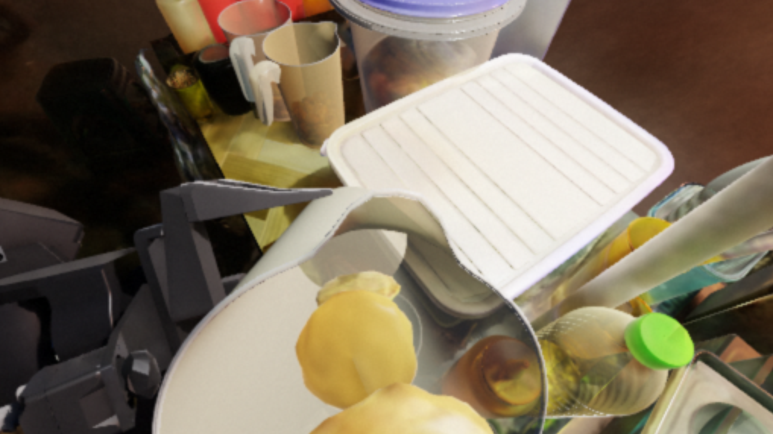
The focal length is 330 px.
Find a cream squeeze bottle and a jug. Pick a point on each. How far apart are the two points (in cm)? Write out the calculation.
Cream squeeze bottle: at (172, 9), depth ≈ 52.9 cm
Jug: at (312, 96), depth ≈ 49.3 cm
Offset across the image ≈ 27.6 cm
Depth offset = 52.9 - 49.3 = 3.6 cm
Straight-line distance = √(offset across the image² + depth offset²) = √(27.6² + 3.6²) = 27.8 cm
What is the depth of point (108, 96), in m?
1.421
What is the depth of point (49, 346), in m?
0.176
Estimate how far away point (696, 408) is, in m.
0.263
